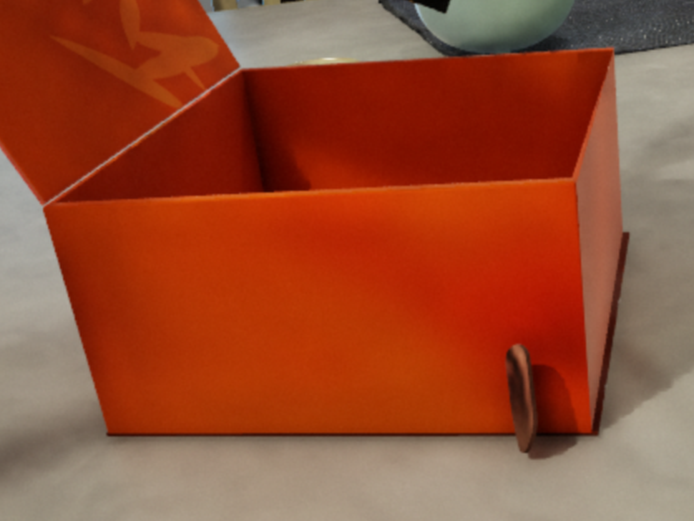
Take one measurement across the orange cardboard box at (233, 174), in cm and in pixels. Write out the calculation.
Actual span ~ 24.2 cm
Opposite edges: (13, 166), (620, 190)
Span in pixels = sqrt((620 - 13)**2 + (190 - 166)**2) = 607 px
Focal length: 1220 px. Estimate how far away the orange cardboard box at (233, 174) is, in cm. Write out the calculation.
Distance = focal length * actual span / span in pixels = 1220 * 24.2 / 607 = 48.6 cm
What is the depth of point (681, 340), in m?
0.523
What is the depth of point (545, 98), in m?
0.614
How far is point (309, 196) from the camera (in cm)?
43.1
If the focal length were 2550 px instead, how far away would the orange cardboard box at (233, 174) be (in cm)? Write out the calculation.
Distance = focal length * actual span / span in pixels = 2550 * 24.2 / 607 = 101.7 cm
